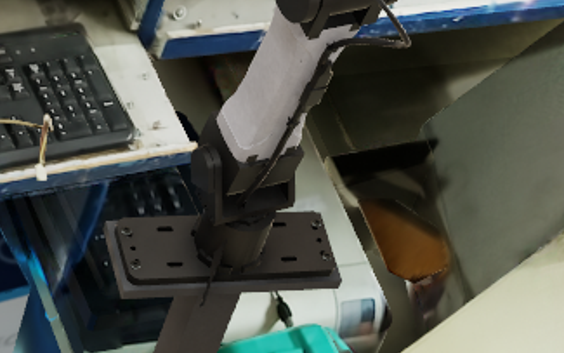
which farther the surface at (377, 306) vs the black keyboard at (87, 119)	surface at (377, 306)
depth of the surface at (481, 185) (meters)	3.59
the surface at (531, 273) distance from viewpoint (meters)	3.40
the surface at (124, 49) camera range (meters)	2.85
